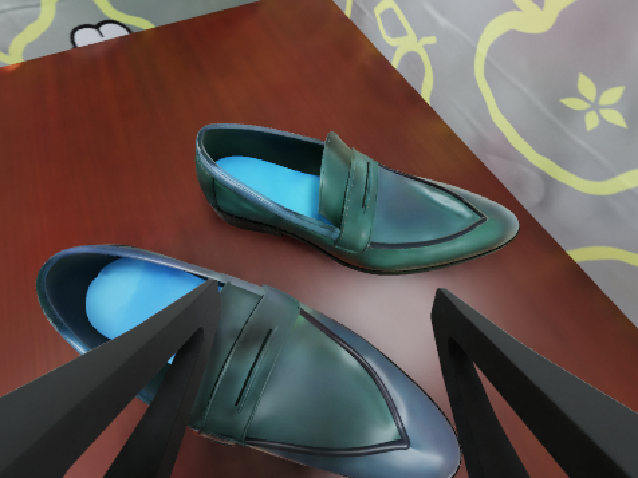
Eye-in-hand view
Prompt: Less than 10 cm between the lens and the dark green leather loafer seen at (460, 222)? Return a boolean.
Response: False

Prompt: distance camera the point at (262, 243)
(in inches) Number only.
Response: 12.5

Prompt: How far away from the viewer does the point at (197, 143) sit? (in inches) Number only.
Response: 8.9

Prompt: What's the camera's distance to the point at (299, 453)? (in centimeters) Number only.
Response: 22.7

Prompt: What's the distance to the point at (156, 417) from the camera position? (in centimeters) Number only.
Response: 9.0

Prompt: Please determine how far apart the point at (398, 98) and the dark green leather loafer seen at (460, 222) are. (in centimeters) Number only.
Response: 21.0

